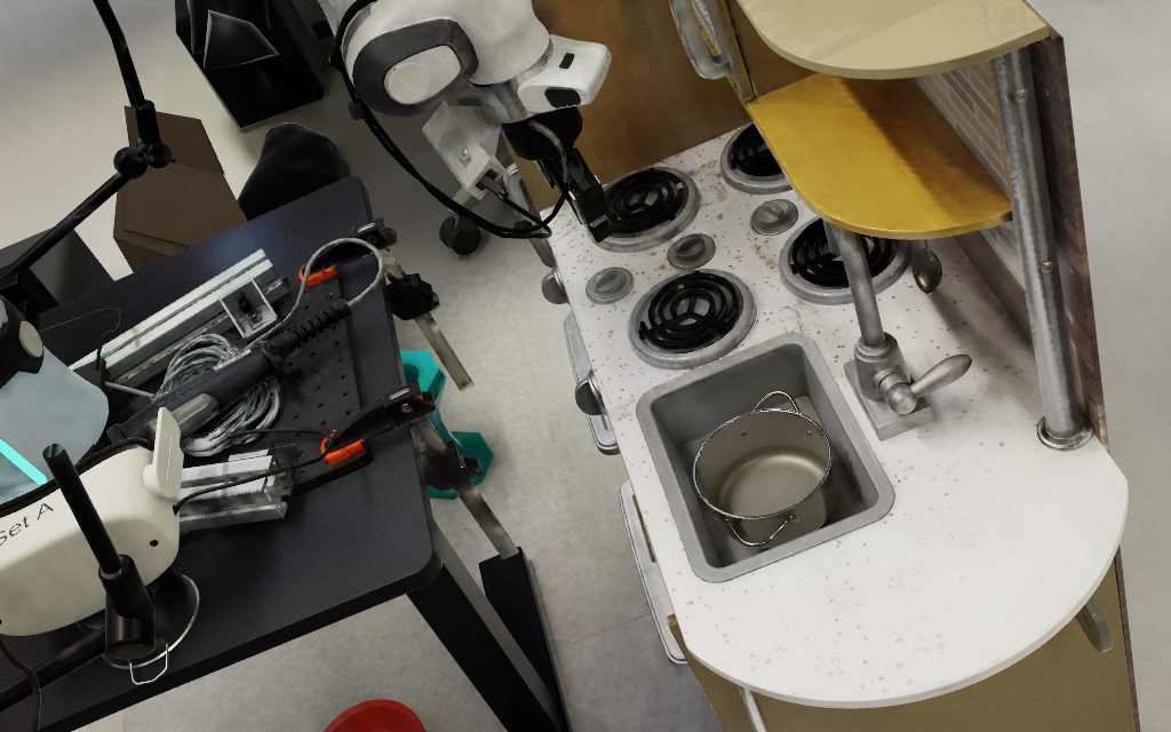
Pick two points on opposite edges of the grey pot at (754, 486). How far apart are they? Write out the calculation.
Physical span ≈ 12.7 cm
Opposite edges: (714, 515), (828, 435)
Span in pixels = √((828 - 714)² + (515 - 435)²) = 139 px
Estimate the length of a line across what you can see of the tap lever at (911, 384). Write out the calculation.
Physical span ≈ 7.3 cm
Opposite edges: (886, 402), (957, 354)
Span in pixels = √((957 - 886)² + (402 - 354)²) = 86 px
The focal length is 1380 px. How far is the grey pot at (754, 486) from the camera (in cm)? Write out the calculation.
Depth = focal length × physical span / span in pixels = 1380 × 12.7 / 139 = 126.1 cm
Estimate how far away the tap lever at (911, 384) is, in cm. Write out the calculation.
Depth = focal length × physical span / span in pixels = 1380 × 7.3 / 86 = 117.1 cm
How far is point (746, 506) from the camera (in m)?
1.316
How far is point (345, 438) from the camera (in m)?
1.219
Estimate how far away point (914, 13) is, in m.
0.924
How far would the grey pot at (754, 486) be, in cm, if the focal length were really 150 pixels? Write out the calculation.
Depth = focal length × physical span / span in pixels = 150 × 12.7 / 139 = 13.7 cm
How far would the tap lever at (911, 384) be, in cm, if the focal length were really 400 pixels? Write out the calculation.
Depth = focal length × physical span / span in pixels = 400 × 7.3 / 86 = 34.0 cm
